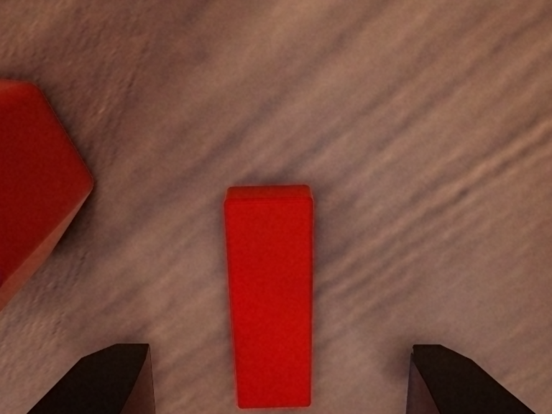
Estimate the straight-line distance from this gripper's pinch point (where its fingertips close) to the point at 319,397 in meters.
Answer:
0.02

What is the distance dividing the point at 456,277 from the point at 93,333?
0.08 metres

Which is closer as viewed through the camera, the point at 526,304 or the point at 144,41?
the point at 144,41

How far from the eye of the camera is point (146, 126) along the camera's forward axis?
0.10 meters

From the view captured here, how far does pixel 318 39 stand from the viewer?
9.4 cm

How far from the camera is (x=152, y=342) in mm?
118

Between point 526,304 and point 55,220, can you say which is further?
point 526,304

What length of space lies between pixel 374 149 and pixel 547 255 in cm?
4.5

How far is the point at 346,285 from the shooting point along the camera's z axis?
113mm

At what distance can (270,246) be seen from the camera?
3.88 inches

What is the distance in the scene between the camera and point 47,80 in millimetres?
96

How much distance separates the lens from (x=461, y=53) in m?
0.10

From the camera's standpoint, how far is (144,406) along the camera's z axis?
0.10 meters

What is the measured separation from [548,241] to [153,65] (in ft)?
0.29

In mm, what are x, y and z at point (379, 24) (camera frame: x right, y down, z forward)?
(19, -33, 94)

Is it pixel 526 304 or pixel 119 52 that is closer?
pixel 119 52

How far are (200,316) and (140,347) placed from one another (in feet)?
0.05

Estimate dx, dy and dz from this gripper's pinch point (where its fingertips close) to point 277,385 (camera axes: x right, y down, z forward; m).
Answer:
(0.000, 0.001, 0.000)

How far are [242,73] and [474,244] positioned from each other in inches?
2.35

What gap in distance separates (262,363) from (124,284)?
0.111 ft

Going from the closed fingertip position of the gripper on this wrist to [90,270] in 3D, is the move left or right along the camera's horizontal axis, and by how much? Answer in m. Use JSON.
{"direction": "left", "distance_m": 0.040}

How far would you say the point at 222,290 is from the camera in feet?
0.37

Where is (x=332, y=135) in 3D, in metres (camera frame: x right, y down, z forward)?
(0.011, -0.014, 0.101)

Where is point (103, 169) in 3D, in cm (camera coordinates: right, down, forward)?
(-3.4, -0.7, 10.3)
